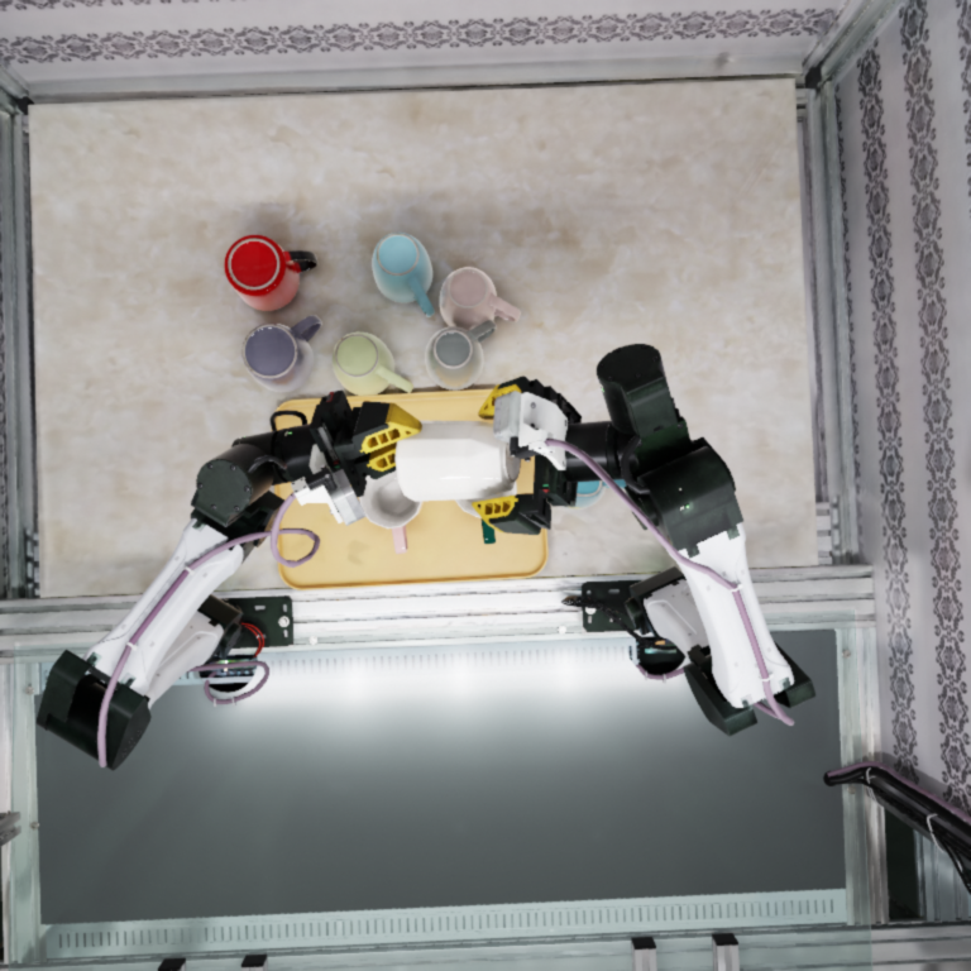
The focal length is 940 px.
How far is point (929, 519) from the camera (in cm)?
117.2
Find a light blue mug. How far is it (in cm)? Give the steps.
Pixel: (398, 258)
Edges: (374, 277), (432, 273)
Apparent size = sqrt((432 - 374)^2 + (277 - 273)^2) = 58 px
Physical size ≈ 8.1 cm
Depth = focal length * physical size / apparent size = 940 * 8.1 / 58 = 131.3 cm
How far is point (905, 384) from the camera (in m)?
1.223
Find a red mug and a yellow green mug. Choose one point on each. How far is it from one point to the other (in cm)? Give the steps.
Red mug: pixel (274, 269), depth ≈ 125.8 cm
Yellow green mug: pixel (352, 357), depth ≈ 123.9 cm
Difference in the image plane ≈ 15.9 cm
Depth difference = 125.8 - 123.9 = 1.9 cm
Straight-line distance = sqrt(difference in the image plane^2 + depth difference^2) = sqrt(15.9^2 + 1.9^2) = 16.0 cm
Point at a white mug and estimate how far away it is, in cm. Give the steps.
Pixel: (449, 473)
Edges: (456, 421), (459, 499)
Apparent size = sqrt((459 - 456)^2 + (499 - 421)^2) = 78 px
Physical size ≈ 7.9 cm
Depth = focal length * physical size / apparent size = 940 * 7.9 / 78 = 95.2 cm
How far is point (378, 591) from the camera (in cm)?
133.1
